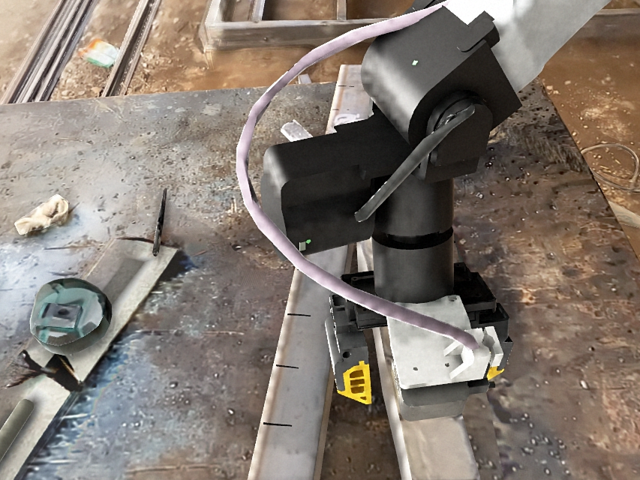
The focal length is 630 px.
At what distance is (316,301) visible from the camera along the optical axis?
55.8 centimetres

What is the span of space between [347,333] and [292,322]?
0.304 feet

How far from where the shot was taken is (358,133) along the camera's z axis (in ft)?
1.29

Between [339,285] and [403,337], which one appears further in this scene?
[403,337]

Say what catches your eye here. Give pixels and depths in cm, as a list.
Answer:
- marker pen (7, 432): 52.0 cm
- cream rag (51, 216): 70.7 cm
- thin dark rod (158, 235): 68.5 cm
- green tape measure (70, 304): 58.4 cm

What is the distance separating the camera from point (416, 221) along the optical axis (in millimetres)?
407

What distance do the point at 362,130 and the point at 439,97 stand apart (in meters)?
0.07

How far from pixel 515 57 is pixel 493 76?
0.61 inches

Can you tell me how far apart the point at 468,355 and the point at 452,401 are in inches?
1.20

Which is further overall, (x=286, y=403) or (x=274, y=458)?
(x=286, y=403)

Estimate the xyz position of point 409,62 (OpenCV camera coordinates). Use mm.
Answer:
(50, -99, 351)

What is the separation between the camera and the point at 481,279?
46.2 centimetres

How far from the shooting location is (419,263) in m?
0.42

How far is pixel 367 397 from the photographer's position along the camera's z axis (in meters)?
0.49

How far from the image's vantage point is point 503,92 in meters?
0.35

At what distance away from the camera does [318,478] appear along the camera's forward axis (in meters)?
0.48

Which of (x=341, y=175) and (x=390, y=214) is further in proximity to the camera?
(x=390, y=214)

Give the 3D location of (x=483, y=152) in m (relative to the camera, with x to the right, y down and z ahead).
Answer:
(0.093, -0.050, 0.360)
